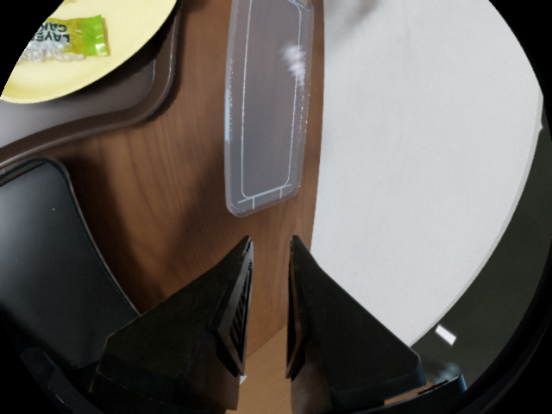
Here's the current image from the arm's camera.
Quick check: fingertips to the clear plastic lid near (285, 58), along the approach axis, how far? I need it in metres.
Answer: 0.220
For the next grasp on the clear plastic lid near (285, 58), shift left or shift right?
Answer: right
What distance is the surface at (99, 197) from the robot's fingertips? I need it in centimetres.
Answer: 16.0
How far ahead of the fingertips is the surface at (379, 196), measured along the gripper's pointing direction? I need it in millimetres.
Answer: 207
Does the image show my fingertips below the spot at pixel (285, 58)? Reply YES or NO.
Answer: YES
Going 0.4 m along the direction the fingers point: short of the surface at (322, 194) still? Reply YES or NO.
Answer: NO
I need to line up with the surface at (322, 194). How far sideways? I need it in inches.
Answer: right by 3.6
